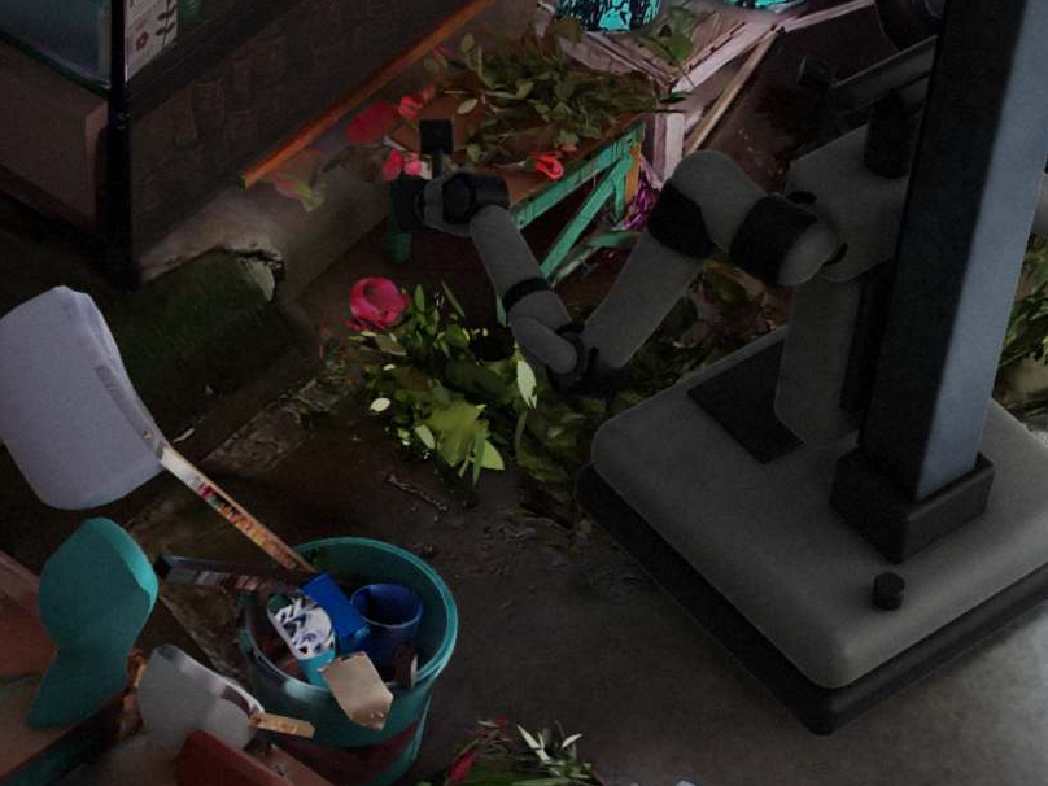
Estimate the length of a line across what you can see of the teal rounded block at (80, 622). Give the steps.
Real span ≈ 11.4 cm
Endpoints: (40, 617), (139, 631)
Span in pixels = sqrt((139 - 40)^2 + (631 - 617)^2) = 100 px
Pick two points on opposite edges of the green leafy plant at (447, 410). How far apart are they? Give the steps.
Real span ≈ 19.4 cm
Endpoints: (416, 464), (491, 336)
Span in pixels = sqrt((491 - 416)^2 + (464 - 336)^2) = 148 px
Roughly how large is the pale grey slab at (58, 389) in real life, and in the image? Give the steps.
Real span ≈ 23.8 cm
Endpoints: (15, 308), (116, 499)
Span in pixels = sqrt((116 - 15)^2 + (499 - 308)^2) = 216 px
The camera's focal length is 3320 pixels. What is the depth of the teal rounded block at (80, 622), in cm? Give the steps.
Depth = focal length * real span / span in pixels = 3320 * 11.4 / 100 = 378.5 cm
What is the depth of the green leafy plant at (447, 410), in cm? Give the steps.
Depth = focal length * real span / span in pixels = 3320 * 19.4 / 148 = 435.2 cm
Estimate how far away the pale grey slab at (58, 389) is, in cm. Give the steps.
Depth = focal length * real span / span in pixels = 3320 * 23.8 / 216 = 365.8 cm
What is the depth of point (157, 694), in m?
3.680
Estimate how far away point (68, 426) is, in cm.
363.5
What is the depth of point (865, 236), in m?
3.791
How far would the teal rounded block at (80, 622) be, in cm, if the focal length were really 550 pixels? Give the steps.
Depth = focal length * real span / span in pixels = 550 * 11.4 / 100 = 62.7 cm
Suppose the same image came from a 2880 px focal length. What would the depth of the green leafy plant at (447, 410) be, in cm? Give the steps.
Depth = focal length * real span / span in pixels = 2880 * 19.4 / 148 = 377.5 cm
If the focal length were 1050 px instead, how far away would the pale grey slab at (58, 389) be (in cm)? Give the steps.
Depth = focal length * real span / span in pixels = 1050 * 23.8 / 216 = 115.7 cm
